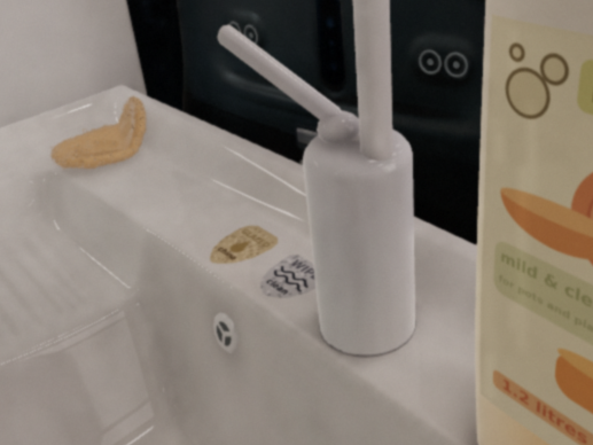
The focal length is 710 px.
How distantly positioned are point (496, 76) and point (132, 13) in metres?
0.91

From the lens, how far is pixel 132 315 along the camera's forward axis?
537mm

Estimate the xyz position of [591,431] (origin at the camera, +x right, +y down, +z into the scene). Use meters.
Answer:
(0.103, 0.073, 0.246)

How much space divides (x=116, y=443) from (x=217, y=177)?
217mm

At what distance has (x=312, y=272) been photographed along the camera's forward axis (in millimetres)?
454

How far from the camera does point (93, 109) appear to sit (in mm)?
709

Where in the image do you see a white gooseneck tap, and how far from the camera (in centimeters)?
[348,209], 33.7 centimeters

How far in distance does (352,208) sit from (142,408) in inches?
11.18

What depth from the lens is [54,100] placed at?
2.416ft

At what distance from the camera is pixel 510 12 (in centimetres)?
20.8

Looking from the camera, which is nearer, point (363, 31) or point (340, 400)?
point (363, 31)

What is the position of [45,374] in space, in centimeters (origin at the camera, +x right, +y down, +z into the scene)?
(-17.8, 10.7, 49.9)

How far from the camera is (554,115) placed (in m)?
0.21

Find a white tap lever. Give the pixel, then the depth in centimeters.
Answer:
(334, 133), 34.0 centimeters

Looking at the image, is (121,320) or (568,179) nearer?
(568,179)

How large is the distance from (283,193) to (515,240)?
0.29 m

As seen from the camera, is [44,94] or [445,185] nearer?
[445,185]

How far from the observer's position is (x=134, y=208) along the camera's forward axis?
1.827 feet

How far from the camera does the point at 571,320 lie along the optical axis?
23.2cm
